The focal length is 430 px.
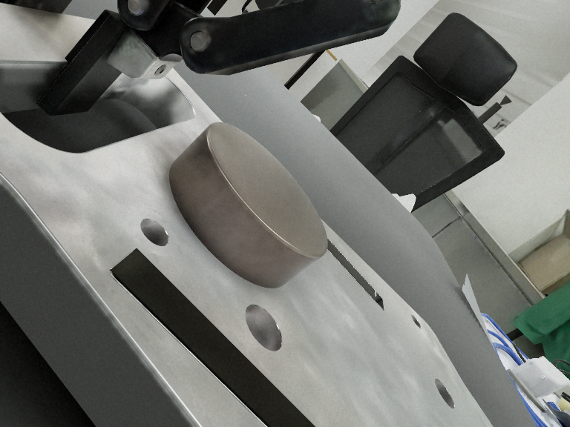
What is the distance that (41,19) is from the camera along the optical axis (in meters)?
0.130

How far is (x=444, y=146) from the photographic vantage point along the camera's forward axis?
130.4 centimetres

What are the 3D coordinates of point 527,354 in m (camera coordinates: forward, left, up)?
(1.563, -0.878, -0.513)

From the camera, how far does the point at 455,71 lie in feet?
4.010

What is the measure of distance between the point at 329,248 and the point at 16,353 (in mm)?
134

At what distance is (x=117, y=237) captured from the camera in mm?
93

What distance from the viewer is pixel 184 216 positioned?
0.119 m

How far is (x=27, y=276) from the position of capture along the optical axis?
8.3 cm

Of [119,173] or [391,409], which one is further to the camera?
[391,409]

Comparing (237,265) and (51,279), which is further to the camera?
(237,265)

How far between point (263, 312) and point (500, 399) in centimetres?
30.9

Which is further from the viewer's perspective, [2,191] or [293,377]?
[293,377]

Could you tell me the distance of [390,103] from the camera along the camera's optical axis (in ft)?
4.487

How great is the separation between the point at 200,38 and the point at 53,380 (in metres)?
0.091

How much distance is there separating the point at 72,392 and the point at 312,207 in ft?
0.317

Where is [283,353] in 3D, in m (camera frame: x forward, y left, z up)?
(0.114, 0.000, -0.037)

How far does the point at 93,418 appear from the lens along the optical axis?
0.084 metres
